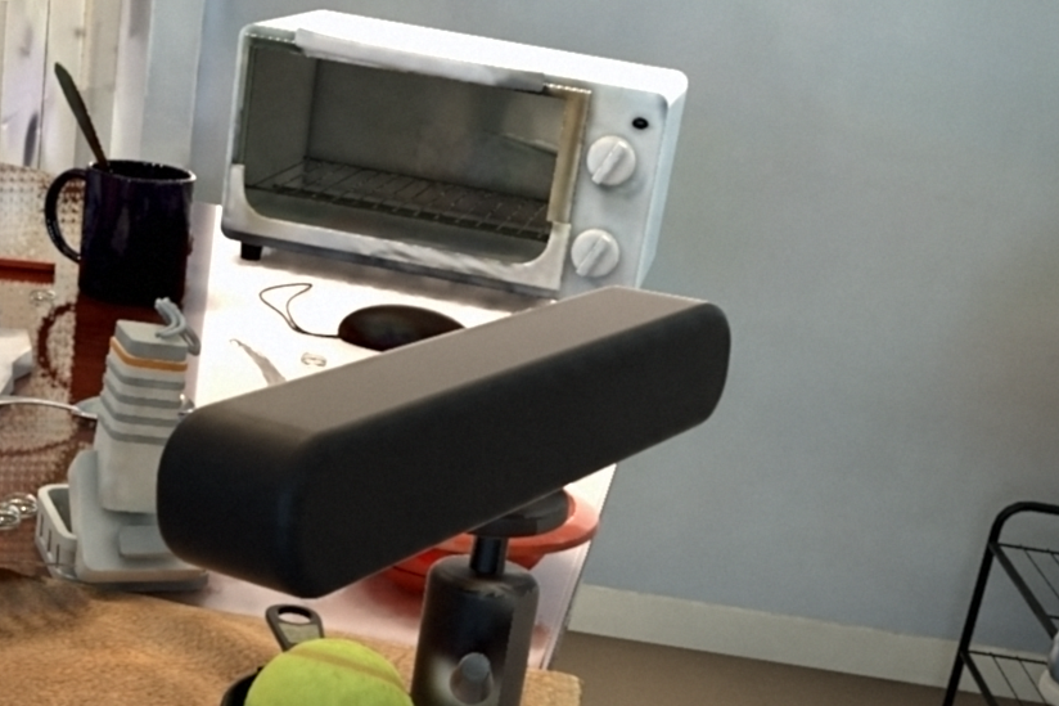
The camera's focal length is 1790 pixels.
- Need to know how long the toaster oven seen at <431, 198> is before moving on. Round it. Write numbers in words.
- thirty-seven centimetres
- depth of the toaster oven seen at <431, 198>
Round it. Write numbers in words.
- one hundred forty-nine centimetres
- Need depth of the dark mug seen at <127, 251> from the camera. Round it. Write numbers in words.
- one hundred thirty-four centimetres
